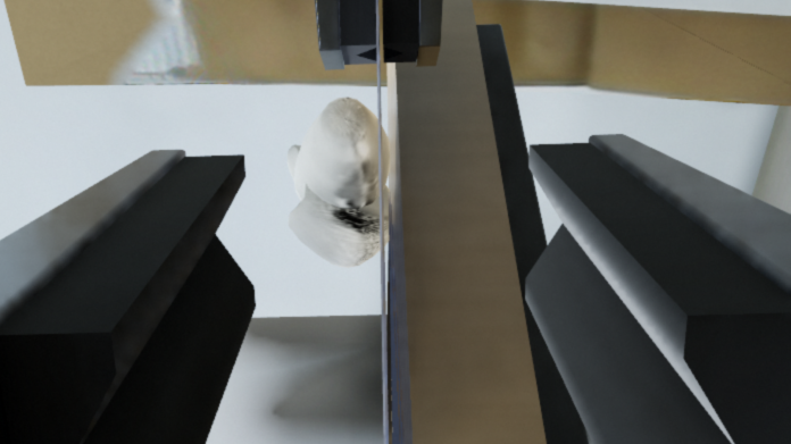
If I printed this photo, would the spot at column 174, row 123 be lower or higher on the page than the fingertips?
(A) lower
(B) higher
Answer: B
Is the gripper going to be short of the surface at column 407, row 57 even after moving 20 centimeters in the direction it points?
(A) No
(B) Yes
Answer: A
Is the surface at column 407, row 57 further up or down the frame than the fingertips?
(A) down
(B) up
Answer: B
